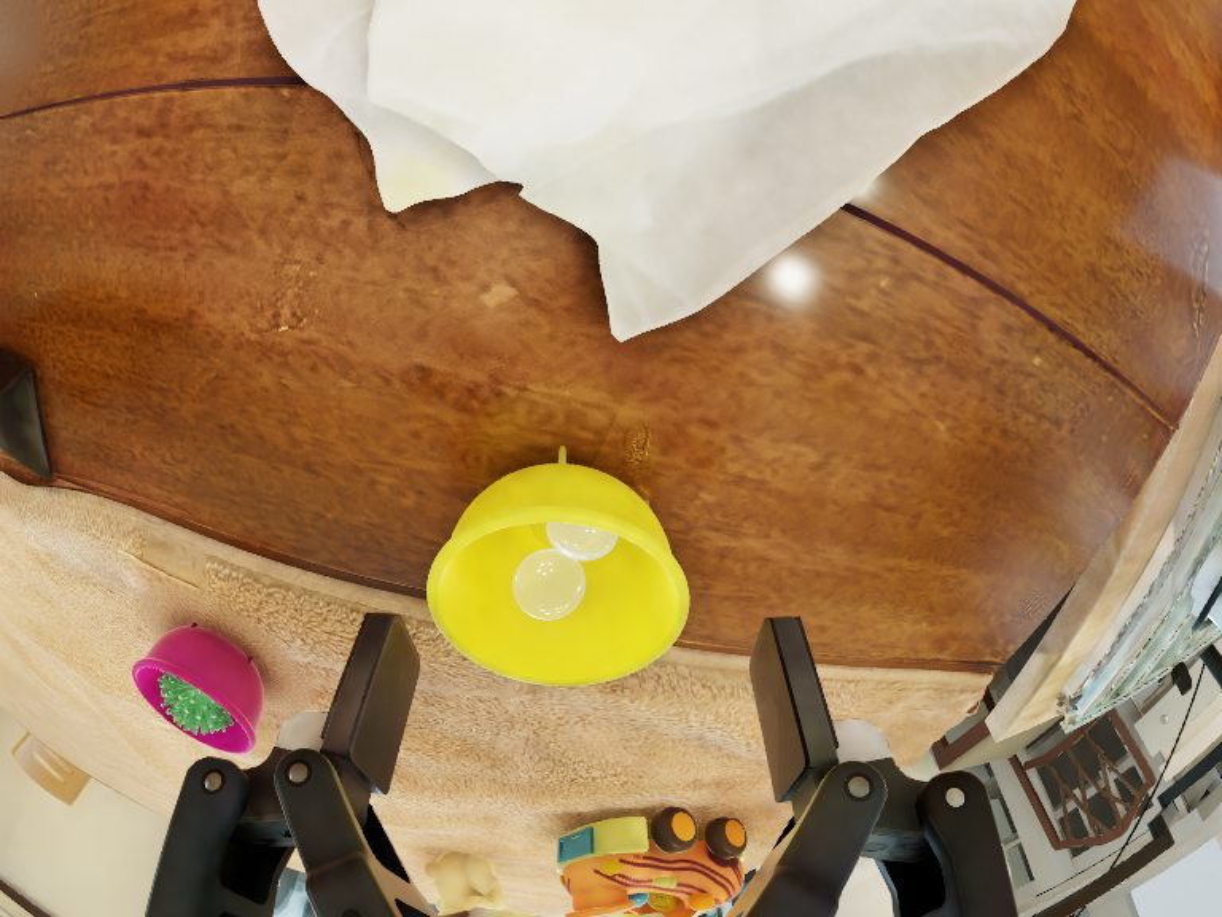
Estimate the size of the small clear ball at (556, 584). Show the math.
Real span ≈ 2.0 cm
Opposite edges: (512, 584), (585, 584)
Span in the image = 585 - 512 = 73 px
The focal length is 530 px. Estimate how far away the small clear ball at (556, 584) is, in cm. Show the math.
Distance = focal length * real span / span in the image = 530 * 2.0 / 73 = 14.5 cm
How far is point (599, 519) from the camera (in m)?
0.100
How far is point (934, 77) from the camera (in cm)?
7.3
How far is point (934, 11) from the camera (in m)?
0.063
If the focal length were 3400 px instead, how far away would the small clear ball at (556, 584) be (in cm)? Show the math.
Distance = focal length * real span / span in the image = 3400 * 2.0 / 73 = 93.2 cm
